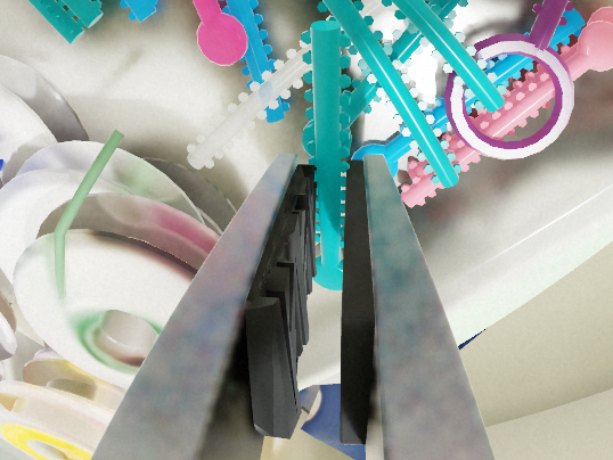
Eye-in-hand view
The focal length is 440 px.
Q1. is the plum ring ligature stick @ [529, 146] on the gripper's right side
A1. Yes

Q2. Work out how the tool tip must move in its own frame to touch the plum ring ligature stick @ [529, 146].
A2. 41 mm to the right; 12 mm up; 7 mm forward

